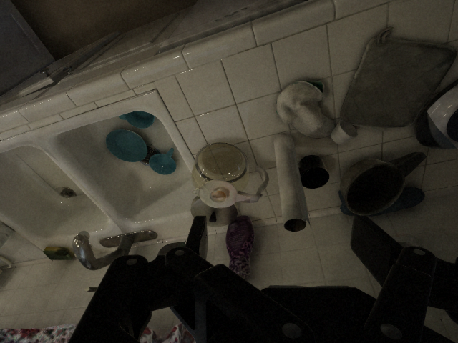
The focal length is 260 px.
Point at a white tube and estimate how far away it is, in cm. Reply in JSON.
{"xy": [294, 211], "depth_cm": 49.5}
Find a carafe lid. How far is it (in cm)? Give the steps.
Position in the image: (220, 196)
Edge pixels: (192, 193), (240, 193)
Apparent size = 240 - 192 = 48 px
Physical size ≈ 11.8 cm
Depth = focal length * physical size / apparent size = 260 * 11.8 / 48 = 63.9 cm
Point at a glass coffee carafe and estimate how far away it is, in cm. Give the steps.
Position in the image: (223, 163)
Edge pixels: (194, 161), (269, 180)
Apparent size = sqrt((269 - 194)^2 + (180 - 161)^2) = 77 px
Physical size ≈ 20.0 cm
Depth = focal length * physical size / apparent size = 260 * 20.0 / 77 = 67.5 cm
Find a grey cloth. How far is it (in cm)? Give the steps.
Position in the image: (379, 76)
Edge pixels: (378, 130), (415, 40)
Apparent size = sqrt((415 - 378)^2 + (130 - 40)^2) = 97 px
Physical size ≈ 20.7 cm
Depth = focal length * physical size / apparent size = 260 * 20.7 / 97 = 55.5 cm
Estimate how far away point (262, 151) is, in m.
0.733
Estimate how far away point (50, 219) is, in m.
1.143
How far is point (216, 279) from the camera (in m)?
0.087
